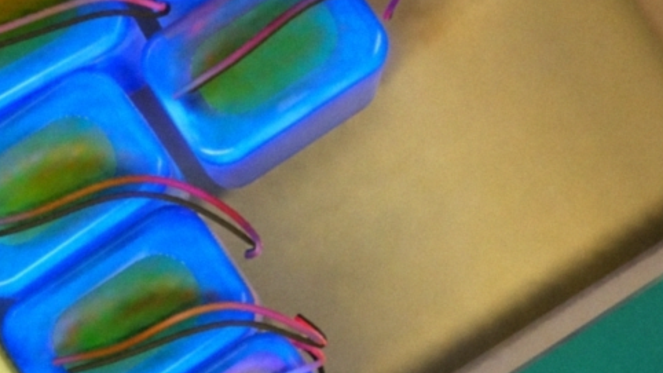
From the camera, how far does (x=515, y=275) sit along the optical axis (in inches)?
17.37

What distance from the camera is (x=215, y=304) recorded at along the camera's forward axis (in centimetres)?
36.4

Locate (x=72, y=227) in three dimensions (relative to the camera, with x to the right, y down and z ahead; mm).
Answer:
(-63, 10, 372)

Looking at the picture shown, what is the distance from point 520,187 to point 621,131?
0.034 metres

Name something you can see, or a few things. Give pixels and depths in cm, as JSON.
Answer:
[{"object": "blue battery pack", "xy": [84, 130], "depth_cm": 37.5}]

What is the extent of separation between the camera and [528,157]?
0.445m

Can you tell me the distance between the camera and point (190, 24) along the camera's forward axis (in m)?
0.377

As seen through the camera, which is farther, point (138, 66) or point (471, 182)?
point (471, 182)

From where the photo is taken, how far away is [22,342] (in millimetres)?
369

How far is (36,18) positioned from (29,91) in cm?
1.9

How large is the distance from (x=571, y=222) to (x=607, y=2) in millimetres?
67

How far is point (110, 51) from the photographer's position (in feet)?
1.247

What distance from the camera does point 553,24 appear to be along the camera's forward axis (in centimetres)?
44.8

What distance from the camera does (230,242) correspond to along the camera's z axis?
0.441 metres

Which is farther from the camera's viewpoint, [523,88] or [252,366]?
[523,88]

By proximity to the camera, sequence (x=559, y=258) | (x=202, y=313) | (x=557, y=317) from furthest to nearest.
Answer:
(x=559, y=258) → (x=557, y=317) → (x=202, y=313)

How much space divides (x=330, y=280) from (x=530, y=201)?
0.063 metres

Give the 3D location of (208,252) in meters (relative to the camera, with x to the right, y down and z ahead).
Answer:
(-0.030, 0.016, 0.372)
